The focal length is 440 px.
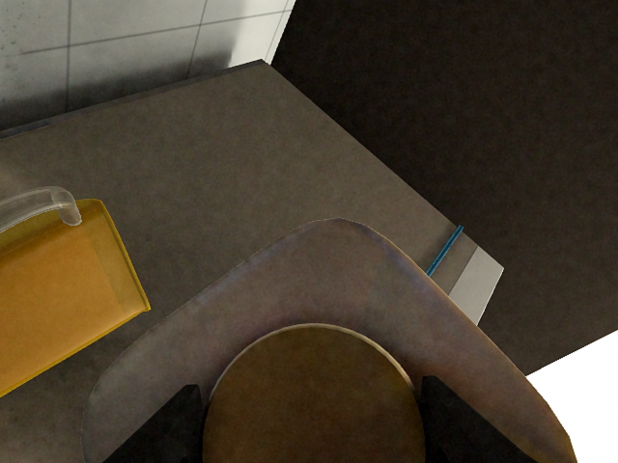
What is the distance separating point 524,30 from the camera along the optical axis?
91.2cm

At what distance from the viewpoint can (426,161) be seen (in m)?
1.162

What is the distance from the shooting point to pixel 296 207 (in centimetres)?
80.6

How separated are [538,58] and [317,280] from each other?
992mm

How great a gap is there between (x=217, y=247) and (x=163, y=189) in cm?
13.0

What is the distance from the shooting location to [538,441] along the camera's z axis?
110 mm

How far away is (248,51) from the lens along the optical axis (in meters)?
1.161

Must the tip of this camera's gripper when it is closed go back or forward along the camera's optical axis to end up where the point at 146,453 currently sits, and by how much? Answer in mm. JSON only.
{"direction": "back", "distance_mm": 32}

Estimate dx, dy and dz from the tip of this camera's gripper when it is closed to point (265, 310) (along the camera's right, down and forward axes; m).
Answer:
(-0.013, -0.017, 0.025)

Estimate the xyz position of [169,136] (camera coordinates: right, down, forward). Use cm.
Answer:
(-24.5, -16.7, 78.0)

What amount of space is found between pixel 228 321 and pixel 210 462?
0.133ft

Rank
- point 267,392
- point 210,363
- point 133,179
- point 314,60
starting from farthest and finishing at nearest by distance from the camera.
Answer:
point 314,60, point 133,179, point 210,363, point 267,392

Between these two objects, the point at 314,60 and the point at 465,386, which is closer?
the point at 465,386

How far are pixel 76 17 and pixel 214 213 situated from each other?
38.0cm

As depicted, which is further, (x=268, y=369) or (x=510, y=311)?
(x=510, y=311)

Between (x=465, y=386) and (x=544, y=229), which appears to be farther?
(x=544, y=229)

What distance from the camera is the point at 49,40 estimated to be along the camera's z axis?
2.295ft

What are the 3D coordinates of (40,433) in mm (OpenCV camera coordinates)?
(-272, 204, 449)

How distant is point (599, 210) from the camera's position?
38.80 inches

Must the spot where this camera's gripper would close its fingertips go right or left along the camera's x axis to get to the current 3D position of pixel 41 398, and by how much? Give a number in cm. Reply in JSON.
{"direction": "left", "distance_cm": 28.2}

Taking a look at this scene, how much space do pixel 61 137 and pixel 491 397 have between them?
733mm

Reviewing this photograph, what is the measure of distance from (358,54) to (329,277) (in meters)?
1.111

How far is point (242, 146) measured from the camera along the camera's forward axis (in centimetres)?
84.6

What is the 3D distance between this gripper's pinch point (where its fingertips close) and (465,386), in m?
0.043

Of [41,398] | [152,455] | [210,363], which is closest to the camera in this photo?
[152,455]

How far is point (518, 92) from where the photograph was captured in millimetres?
970

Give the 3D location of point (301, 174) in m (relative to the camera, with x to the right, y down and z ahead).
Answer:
(-0.014, -0.112, 0.870)
